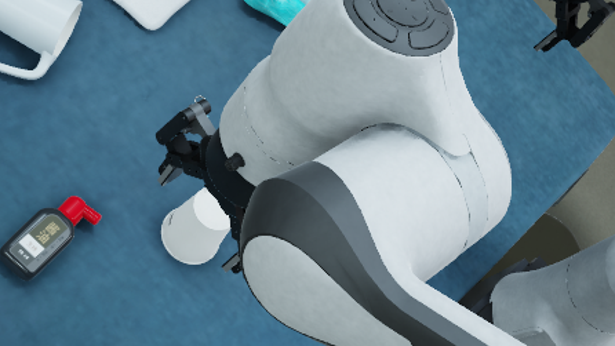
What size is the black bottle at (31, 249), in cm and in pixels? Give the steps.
True size ~ 8.1 cm
Edges: (11, 270), (64, 216)
Size in the image = sqrt((64 - 11)**2 + (270 - 216)**2) = 76 px
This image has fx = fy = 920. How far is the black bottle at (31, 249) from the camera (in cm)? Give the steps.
Distance = focal length * true size / size in the image = 920 * 8.1 / 76 = 98.1 cm
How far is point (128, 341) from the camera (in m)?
1.018
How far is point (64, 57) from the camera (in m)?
1.135
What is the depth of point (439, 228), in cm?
51.2
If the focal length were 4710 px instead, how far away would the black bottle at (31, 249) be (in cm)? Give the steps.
Distance = focal length * true size / size in the image = 4710 * 8.1 / 76 = 502.0 cm
